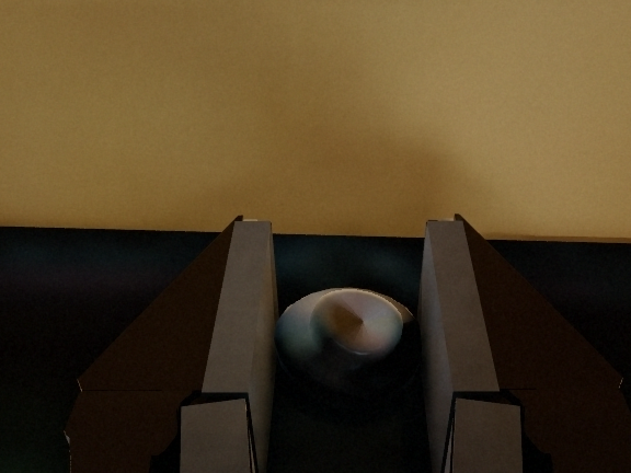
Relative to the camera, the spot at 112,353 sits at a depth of 0.097 metres.
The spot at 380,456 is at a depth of 0.116 metres.
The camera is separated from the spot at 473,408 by 0.087 metres.
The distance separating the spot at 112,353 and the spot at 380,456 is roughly 0.048 metres.
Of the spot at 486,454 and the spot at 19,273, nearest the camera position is the spot at 486,454.
